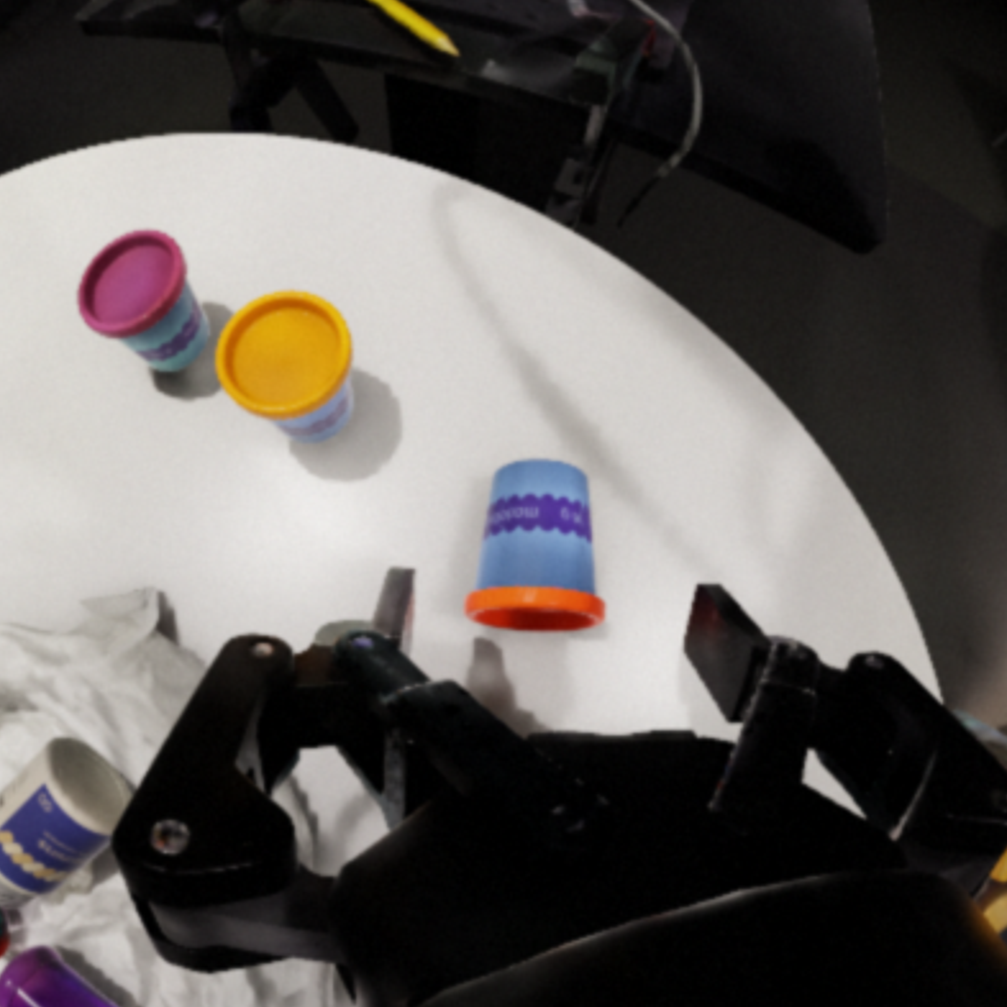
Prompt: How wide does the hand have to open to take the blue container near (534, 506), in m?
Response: About 0.039m, judging by the image.

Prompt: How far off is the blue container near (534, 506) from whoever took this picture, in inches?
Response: Estimated at 8.3in.

